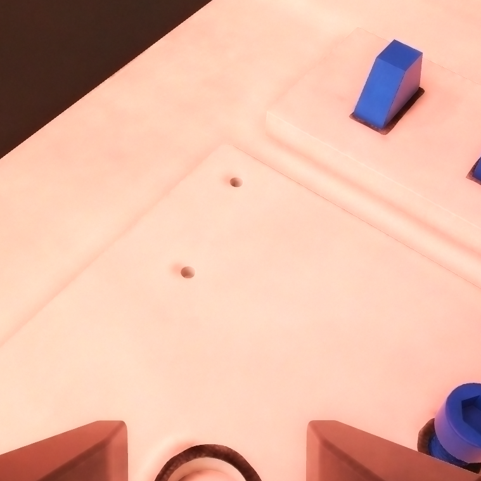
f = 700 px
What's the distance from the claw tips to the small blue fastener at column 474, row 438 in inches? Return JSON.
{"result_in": 2.0}
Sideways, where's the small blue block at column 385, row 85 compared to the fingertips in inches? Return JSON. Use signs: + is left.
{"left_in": -1.7}
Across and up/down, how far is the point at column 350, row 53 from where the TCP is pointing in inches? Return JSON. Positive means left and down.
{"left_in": -1.5, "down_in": -3.0}
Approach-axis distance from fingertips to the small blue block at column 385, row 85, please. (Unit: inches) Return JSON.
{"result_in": 3.7}
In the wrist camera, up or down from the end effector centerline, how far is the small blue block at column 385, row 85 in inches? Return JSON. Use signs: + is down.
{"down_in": -2.5}
